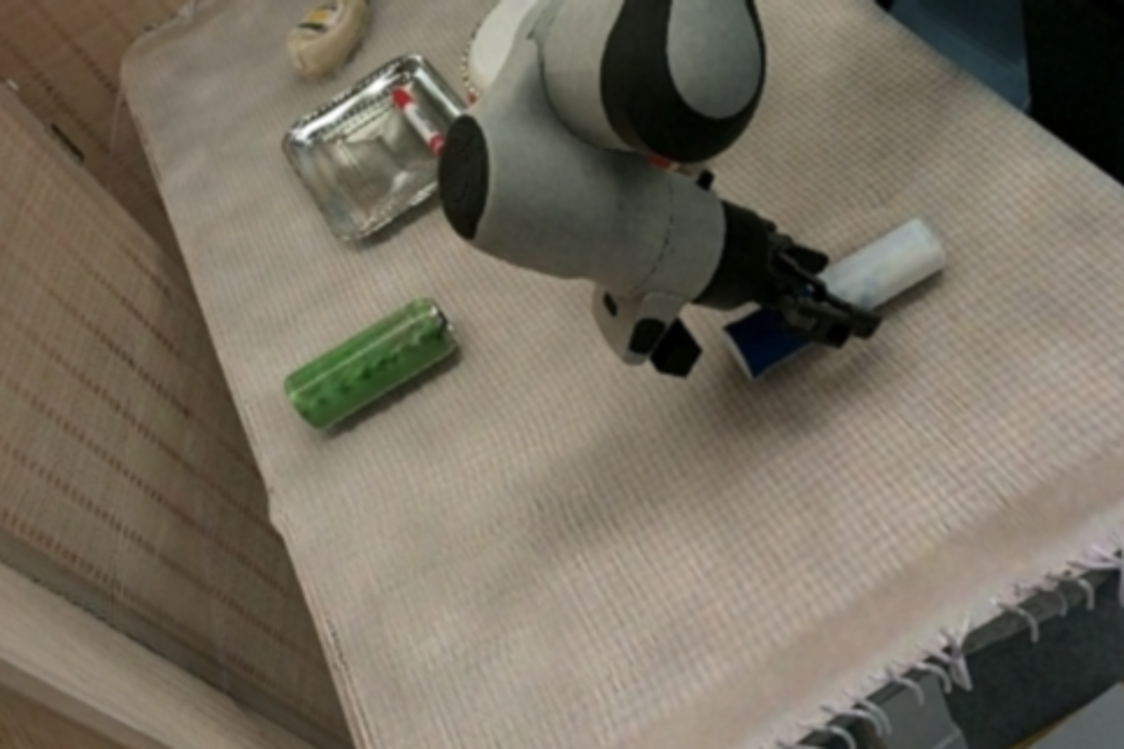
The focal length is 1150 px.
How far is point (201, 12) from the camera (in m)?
1.56
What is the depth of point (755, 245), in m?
0.79
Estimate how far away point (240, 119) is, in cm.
136.9
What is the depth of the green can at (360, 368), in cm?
98.6
